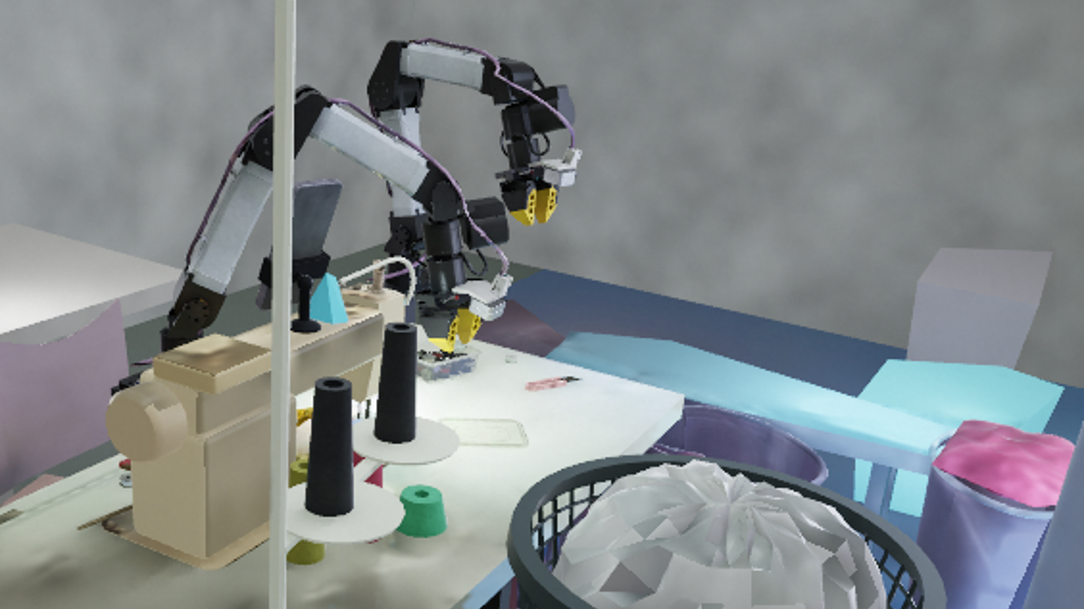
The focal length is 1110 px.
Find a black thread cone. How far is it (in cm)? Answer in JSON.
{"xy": [327, 419], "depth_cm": 92.2}
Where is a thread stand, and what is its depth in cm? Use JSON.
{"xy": [291, 527], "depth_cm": 93.3}
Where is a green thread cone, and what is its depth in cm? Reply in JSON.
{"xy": [433, 523], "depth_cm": 129.8}
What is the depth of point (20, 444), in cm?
192.6
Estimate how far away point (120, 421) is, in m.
1.12
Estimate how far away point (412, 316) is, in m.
2.20
